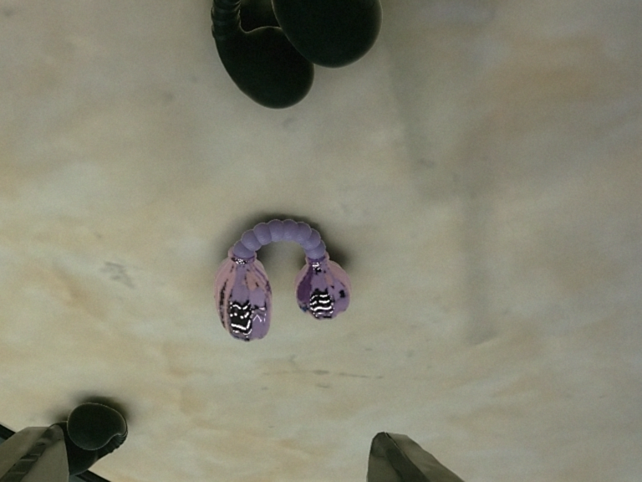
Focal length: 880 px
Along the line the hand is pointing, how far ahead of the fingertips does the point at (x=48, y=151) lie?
The point at (x=48, y=151): 5.3 cm.
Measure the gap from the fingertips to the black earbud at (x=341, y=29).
6.4 cm away.
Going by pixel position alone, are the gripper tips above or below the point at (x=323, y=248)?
The gripper tips appear below the point at (x=323, y=248) in the photo.
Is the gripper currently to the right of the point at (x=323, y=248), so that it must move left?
No
